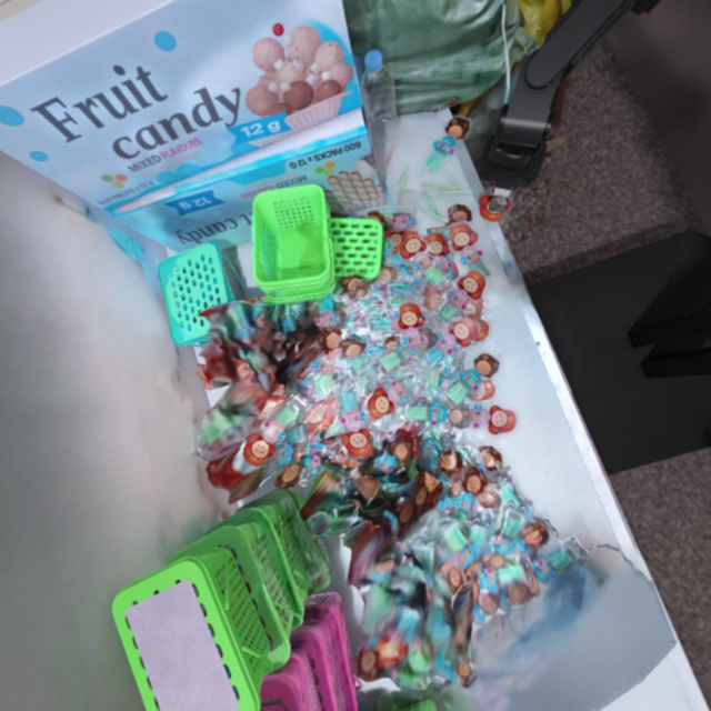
The range from the camera to the turquoise perforated tray at [197, 331] is seventy-nine centimetres.
The range from the camera to pixel [322, 531] is seventy centimetres.
The range from the camera to the translucent sheet at [609, 628] is sixty-seven centimetres.
The range from the camera to the empty green basket at [309, 244] is seventy-eight centimetres.
The range from the camera to pixel [500, 30] is seventy centimetres.
The range from the camera to pixel [244, 88] is fifty-three centimetres.
The scene depth at pixel [281, 687] is fifty-one centimetres.
